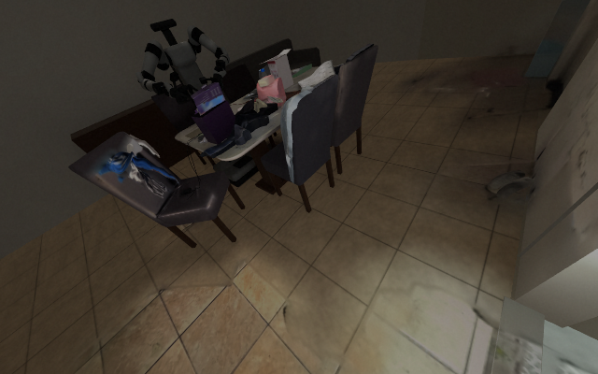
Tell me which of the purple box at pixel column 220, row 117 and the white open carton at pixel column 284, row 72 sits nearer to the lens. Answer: The purple box.
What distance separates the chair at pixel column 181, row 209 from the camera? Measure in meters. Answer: Close to 1.37 metres.
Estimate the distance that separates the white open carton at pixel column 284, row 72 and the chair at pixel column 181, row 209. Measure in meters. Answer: roughly 1.41 metres
